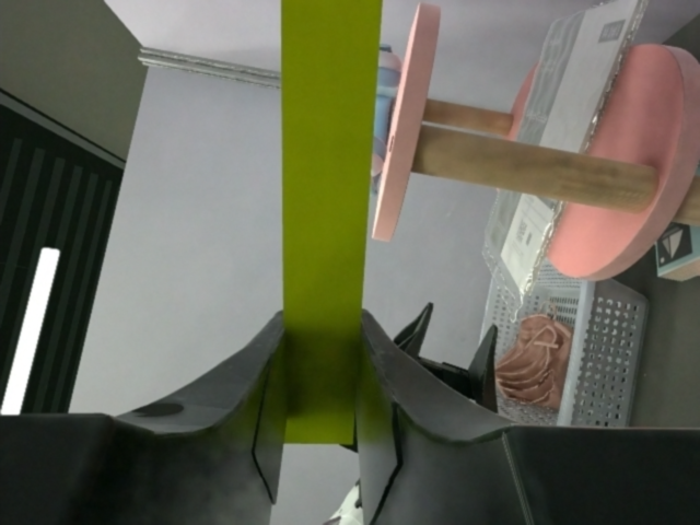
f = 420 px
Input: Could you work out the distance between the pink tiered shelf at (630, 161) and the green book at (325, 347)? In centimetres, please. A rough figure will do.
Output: about 28 centimetres
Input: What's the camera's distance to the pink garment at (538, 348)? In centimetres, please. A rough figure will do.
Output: about 74 centimetres
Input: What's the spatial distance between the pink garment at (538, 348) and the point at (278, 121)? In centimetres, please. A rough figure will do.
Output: about 71 centimetres
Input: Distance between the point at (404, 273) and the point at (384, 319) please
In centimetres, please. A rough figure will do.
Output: about 11 centimetres
